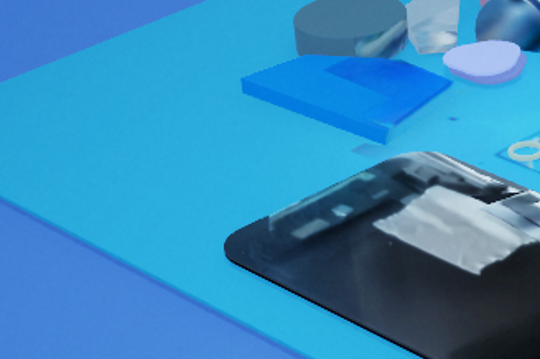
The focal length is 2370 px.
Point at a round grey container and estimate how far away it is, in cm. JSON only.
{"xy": [359, 15], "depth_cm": 70.7}
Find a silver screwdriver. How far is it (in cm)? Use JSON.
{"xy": [532, 28], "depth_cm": 69.8}
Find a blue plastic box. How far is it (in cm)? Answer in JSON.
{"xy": [351, 101], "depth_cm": 67.0}
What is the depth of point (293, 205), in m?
0.62
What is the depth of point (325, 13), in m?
0.71
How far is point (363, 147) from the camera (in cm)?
65.5
